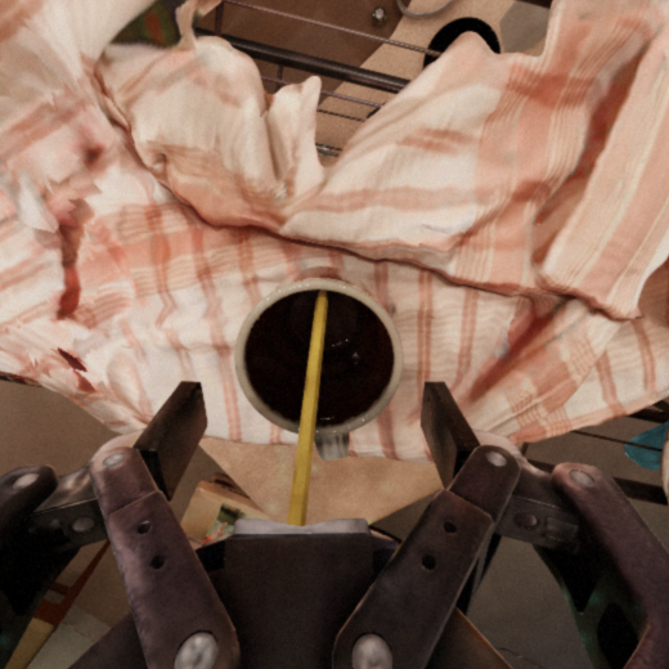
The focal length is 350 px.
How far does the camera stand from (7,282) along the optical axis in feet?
0.64

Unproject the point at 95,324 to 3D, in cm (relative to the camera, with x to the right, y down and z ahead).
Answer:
(-15.3, -0.6, 22.4)

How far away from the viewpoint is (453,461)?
10.4 centimetres

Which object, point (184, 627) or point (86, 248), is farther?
point (86, 248)

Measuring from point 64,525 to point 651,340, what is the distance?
1.077 feet

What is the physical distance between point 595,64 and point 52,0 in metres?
0.26

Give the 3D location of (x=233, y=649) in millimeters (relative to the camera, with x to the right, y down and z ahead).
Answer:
(-15, 47, 53)

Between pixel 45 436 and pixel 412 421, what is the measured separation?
6.142ft

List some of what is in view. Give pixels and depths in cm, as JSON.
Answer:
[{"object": "yellow pencil", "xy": [305, 454], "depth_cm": 15.3}]

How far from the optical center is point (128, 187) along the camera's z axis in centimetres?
20.5

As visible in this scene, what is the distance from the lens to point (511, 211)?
0.633 ft

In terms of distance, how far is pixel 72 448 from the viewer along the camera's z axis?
5.081ft

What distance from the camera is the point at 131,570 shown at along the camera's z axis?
0.06 meters

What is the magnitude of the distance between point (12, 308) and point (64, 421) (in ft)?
5.47

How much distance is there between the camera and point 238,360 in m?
0.16

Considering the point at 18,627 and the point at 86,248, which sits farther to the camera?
the point at 86,248

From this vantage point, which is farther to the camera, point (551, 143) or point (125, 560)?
point (551, 143)

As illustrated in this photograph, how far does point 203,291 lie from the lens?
0.23 metres
